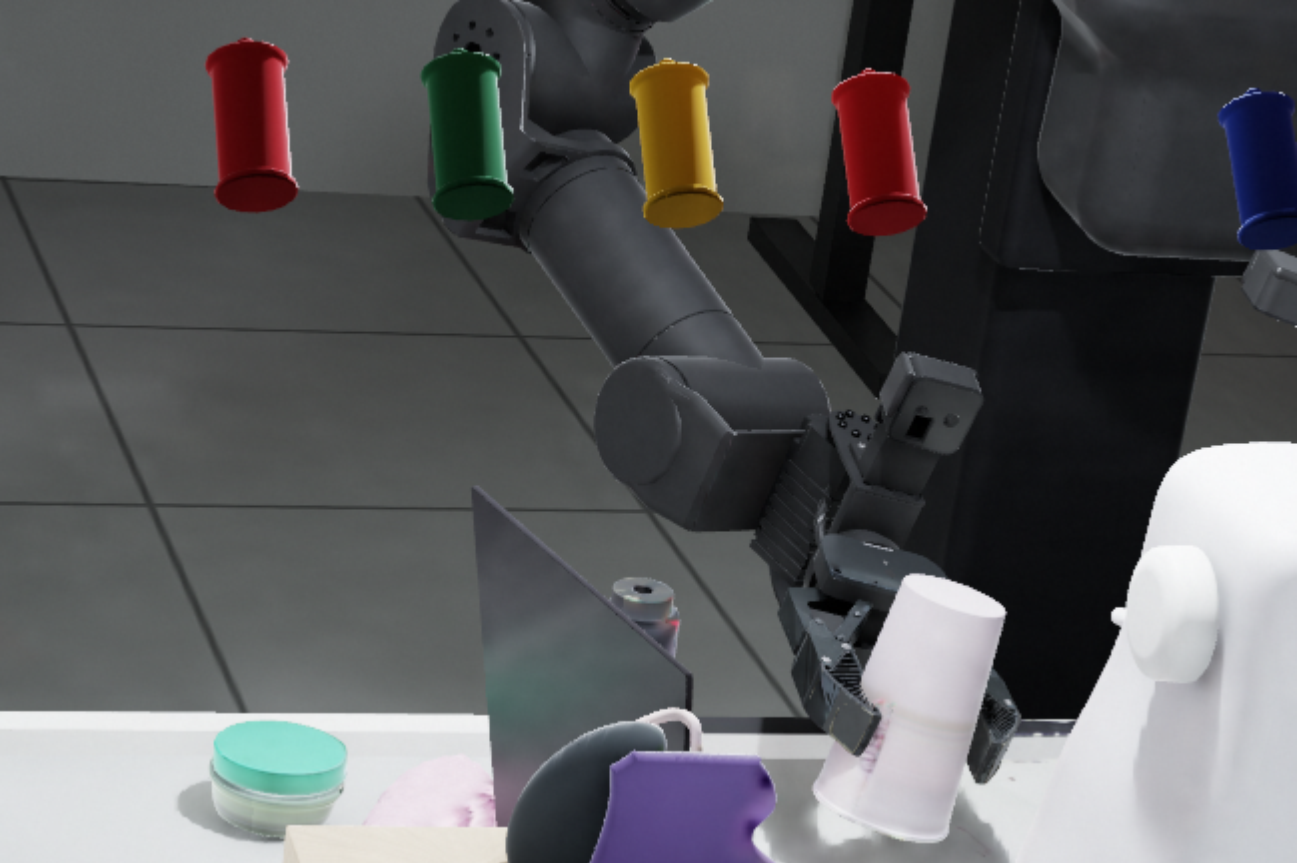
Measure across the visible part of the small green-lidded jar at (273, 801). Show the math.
True size ≈ 6.2 cm
Edge pixels: (212, 790), (331, 813)
Size in the image = √((331 − 212)² + (813 − 790)²) = 121 px
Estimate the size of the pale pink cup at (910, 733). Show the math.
True size ≈ 13.3 cm
Edge pixels: (872, 830), (969, 587)
Size in the image = √((969 − 872)² + (830 − 587)²) = 262 px
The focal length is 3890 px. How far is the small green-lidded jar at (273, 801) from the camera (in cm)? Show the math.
Distance = focal length × true size / size in the image = 3890 × 6.2 / 121 = 199.3 cm
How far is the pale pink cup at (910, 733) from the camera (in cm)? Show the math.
Distance = focal length × true size / size in the image = 3890 × 13.3 / 262 = 197.5 cm
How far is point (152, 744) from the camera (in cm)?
204.4
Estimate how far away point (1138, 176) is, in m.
2.233
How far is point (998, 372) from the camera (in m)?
2.441
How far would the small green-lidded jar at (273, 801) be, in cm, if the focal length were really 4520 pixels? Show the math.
Distance = focal length × true size / size in the image = 4520 × 6.2 / 121 = 231.6 cm
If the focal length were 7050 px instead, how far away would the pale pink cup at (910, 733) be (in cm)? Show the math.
Distance = focal length × true size / size in the image = 7050 × 13.3 / 262 = 357.9 cm
